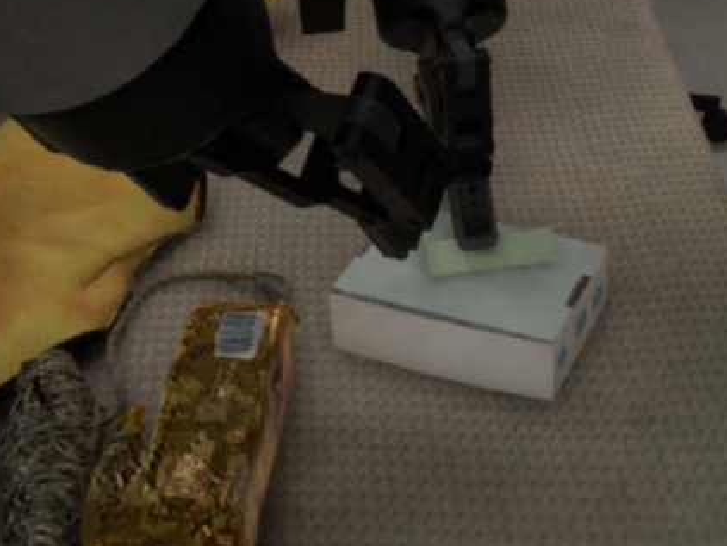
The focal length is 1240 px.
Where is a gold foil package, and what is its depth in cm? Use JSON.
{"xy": [212, 414], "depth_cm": 57.7}
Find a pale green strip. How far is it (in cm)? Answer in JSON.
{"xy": [521, 252], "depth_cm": 68.5}
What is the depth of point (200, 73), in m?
0.320
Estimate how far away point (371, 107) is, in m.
0.350
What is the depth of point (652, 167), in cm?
84.4
